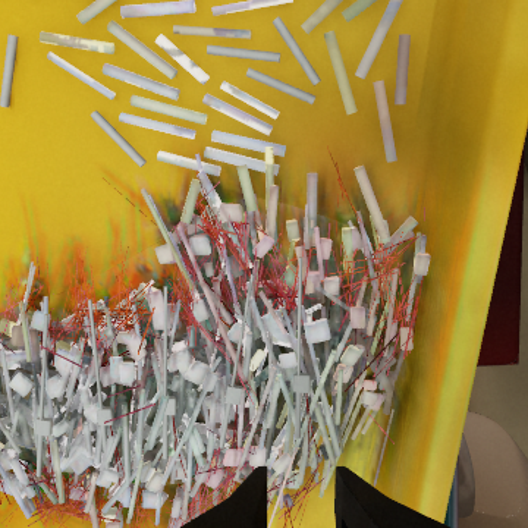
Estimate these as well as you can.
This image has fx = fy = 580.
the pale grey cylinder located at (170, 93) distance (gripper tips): 14.7 centimetres
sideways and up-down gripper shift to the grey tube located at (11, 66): 10.8 centimetres left, 11.9 centimetres up
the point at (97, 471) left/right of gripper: left
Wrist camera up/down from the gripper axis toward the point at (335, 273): up
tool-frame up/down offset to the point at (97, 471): 4.8 centimetres down
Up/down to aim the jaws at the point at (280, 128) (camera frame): up
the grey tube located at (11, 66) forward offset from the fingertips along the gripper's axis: 9.4 centimetres
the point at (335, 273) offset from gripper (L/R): 1.7 centimetres right
